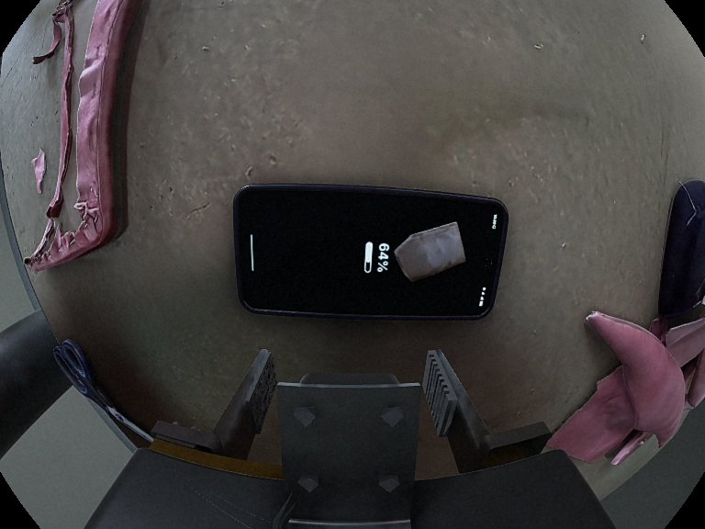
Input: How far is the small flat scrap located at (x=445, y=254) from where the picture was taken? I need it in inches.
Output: Approximately 6.2 inches.
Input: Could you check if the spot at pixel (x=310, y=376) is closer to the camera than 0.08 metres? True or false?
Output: True
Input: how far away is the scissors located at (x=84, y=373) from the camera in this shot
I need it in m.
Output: The camera is 0.197 metres from the scissors located at (x=84, y=373).
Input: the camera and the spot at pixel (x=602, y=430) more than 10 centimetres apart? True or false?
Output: True
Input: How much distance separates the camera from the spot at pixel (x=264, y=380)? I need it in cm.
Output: Maybe 12.2 centimetres.
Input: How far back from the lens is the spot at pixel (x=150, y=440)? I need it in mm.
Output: 226 millimetres or so.
